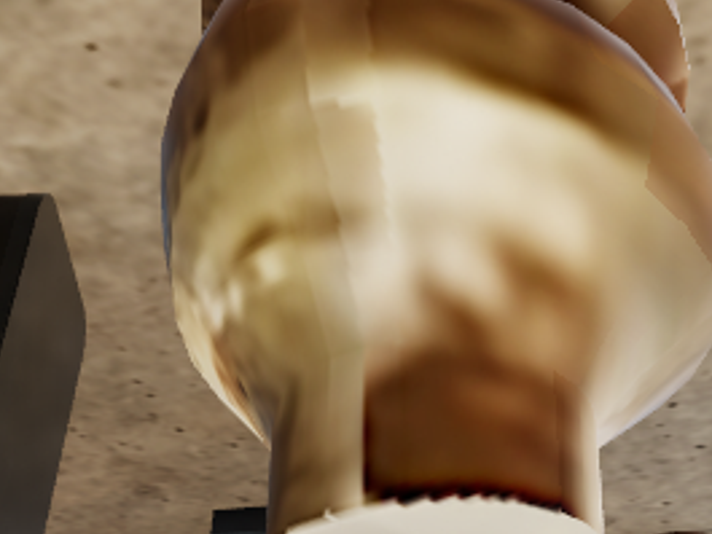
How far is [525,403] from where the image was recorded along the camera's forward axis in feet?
0.32

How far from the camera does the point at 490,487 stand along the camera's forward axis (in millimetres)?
92

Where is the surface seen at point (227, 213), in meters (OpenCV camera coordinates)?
(-0.010, -0.004, 0.103)

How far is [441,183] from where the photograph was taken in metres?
0.10

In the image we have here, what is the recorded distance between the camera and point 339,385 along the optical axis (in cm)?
9.7

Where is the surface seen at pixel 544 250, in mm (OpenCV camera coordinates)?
(15, -1, 98)

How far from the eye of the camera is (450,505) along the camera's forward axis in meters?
0.09

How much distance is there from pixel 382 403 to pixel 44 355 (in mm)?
38

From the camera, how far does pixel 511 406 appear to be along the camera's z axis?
96 millimetres

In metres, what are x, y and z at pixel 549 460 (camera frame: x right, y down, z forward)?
(0.014, 0.014, 0.096)

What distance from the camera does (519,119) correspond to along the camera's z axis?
0.10m

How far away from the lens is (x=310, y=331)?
0.327ft

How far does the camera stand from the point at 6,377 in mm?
106
